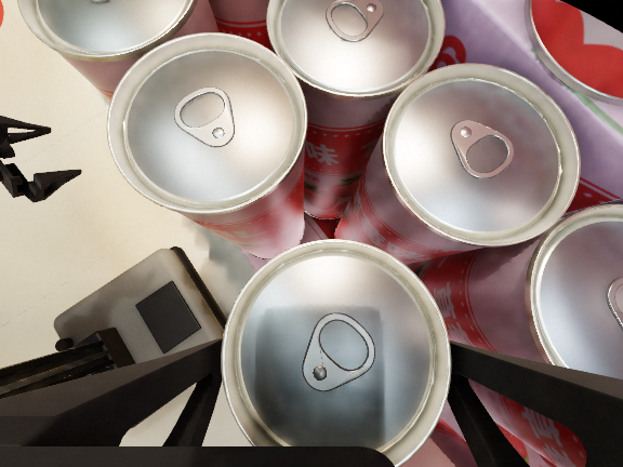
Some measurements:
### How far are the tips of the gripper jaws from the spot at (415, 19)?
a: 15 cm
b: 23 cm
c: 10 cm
a

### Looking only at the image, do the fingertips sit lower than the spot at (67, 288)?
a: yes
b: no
a

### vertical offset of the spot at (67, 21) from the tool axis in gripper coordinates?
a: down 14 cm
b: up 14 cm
b

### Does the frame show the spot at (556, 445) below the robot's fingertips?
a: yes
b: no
a

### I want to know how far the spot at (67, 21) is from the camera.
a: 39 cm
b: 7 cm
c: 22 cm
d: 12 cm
d

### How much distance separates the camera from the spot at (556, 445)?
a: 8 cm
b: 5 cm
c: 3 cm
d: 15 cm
d

